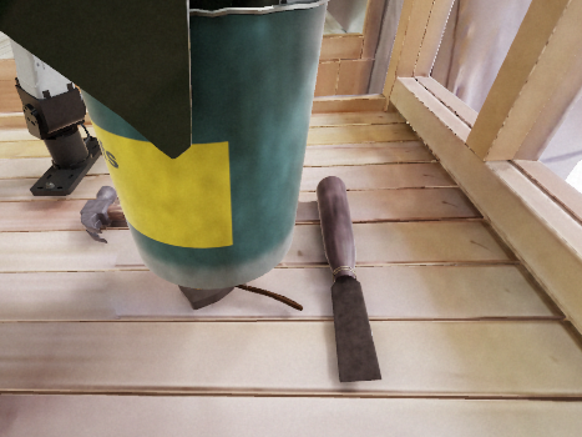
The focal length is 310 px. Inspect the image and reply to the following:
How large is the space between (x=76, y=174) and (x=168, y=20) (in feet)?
1.749

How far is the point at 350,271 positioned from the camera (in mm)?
377

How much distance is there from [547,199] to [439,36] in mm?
438

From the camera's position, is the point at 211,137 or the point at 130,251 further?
the point at 130,251

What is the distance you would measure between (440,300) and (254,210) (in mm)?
275

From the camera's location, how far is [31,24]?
8.6cm

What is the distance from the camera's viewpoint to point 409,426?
0.285 m

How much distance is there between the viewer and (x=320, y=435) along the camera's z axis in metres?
0.270

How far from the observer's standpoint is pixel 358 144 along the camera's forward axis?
67.0cm

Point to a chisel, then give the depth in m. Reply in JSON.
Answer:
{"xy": [350, 340], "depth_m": 0.324}

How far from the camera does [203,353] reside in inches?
12.35

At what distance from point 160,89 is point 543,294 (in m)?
0.463

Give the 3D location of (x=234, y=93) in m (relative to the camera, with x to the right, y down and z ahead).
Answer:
(-0.032, -0.065, 0.167)

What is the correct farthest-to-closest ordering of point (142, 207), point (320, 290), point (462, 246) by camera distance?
point (462, 246)
point (320, 290)
point (142, 207)

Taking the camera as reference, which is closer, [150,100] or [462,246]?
[150,100]

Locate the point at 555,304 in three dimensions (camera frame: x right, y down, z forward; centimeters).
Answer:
(28.5, 9.9, 39.9)

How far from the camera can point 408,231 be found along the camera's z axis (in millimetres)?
478

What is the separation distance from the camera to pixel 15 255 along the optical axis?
1.297ft
